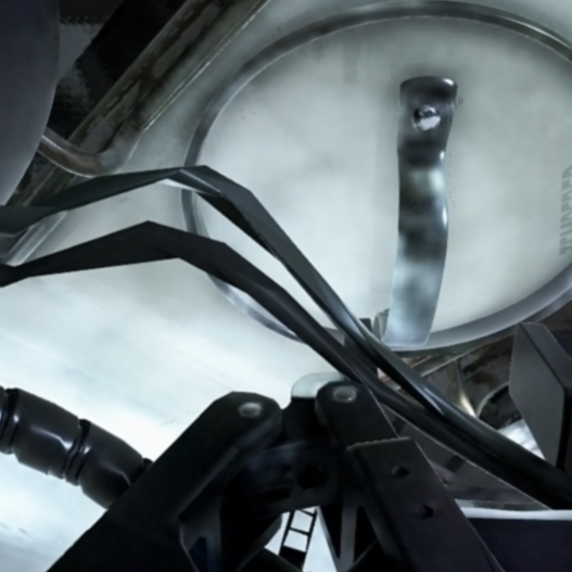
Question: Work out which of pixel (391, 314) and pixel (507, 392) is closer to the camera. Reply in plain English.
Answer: That's pixel (391, 314).

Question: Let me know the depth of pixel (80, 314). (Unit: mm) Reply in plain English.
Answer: I'd estimate 290 mm.

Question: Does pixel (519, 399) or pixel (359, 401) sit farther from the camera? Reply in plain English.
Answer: Pixel (519, 399), it's more distant.

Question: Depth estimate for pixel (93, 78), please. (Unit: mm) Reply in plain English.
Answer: That's 219 mm.

